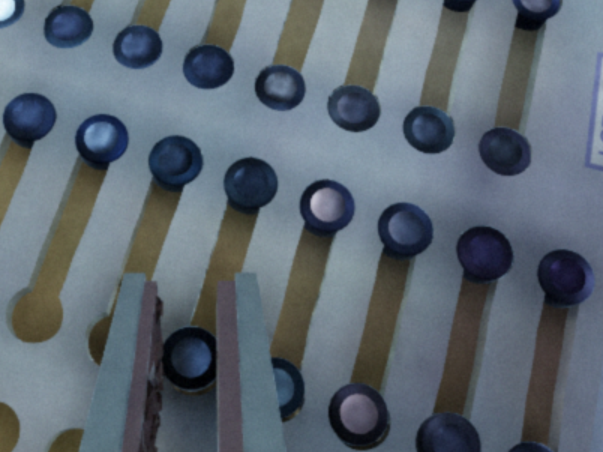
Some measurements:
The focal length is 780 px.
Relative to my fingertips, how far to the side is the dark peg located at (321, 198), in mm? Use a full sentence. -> Seen from the wrist camera, the dark peg located at (321, 198) is offset from the fingertips by 25 millimetres right.
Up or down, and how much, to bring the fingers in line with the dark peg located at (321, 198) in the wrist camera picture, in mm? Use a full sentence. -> Viewed through the wrist-mounted camera, the dark peg located at (321, 198) is displaced vertically from the gripper's boresight by 10 millimetres up.
